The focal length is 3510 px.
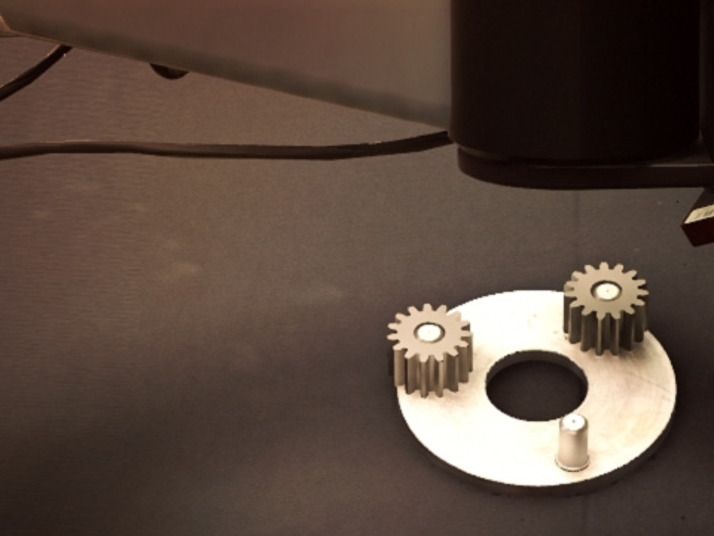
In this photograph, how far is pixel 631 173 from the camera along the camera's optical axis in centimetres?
121.3

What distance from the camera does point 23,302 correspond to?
5.875 feet

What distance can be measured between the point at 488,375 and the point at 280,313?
0.12 metres

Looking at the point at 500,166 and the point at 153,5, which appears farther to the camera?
the point at 153,5

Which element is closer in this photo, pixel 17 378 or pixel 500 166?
pixel 500 166

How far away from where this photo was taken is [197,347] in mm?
1764

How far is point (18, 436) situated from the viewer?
1.72m

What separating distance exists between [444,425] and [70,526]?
18.8 cm

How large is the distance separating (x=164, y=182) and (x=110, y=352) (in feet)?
0.43

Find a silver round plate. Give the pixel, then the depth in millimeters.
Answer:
(591,448), 1693 millimeters

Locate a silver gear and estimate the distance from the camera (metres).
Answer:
(426, 377), 1.712 metres

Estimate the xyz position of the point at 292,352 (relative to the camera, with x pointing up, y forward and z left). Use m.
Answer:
(-0.042, 1.760, 0.032)

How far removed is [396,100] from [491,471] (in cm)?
45.6

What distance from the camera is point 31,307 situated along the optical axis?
70.40 inches

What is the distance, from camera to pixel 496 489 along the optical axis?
1.68 metres

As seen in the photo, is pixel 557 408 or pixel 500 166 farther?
pixel 557 408

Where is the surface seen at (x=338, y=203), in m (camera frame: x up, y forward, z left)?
(0.034, 1.842, 0.010)

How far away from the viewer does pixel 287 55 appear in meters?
1.30

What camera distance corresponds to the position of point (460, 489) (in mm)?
1687
